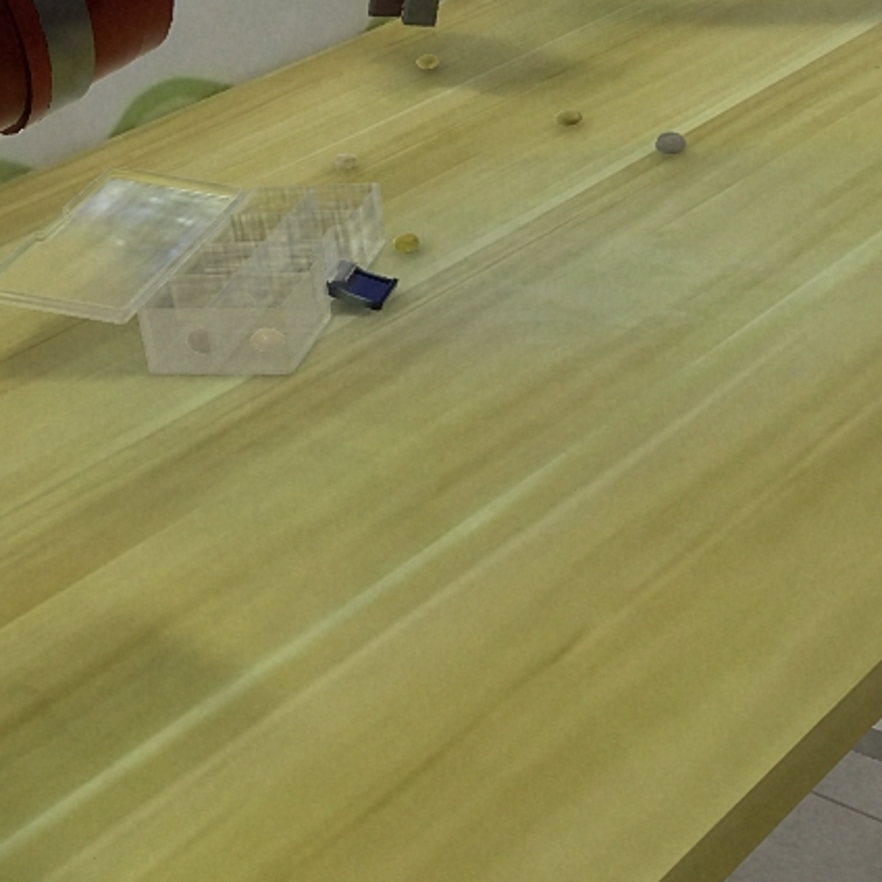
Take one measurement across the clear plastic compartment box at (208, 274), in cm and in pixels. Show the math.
Physical size ≈ 16.7 cm
Endpoints: (0, 261), (394, 287)
Size in pixels = sqrt((394 - 0)^2 + (287 - 261)^2) = 395 px
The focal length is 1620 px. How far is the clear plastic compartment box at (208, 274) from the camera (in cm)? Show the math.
Depth = focal length * physical size / size in pixels = 1620 * 16.7 / 395 = 68.5 cm
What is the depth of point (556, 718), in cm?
41.5
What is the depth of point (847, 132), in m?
0.76
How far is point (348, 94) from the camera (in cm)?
97.0
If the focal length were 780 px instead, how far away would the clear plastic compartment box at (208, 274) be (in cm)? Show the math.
Depth = focal length * physical size / size in pixels = 780 * 16.7 / 395 = 33.0 cm
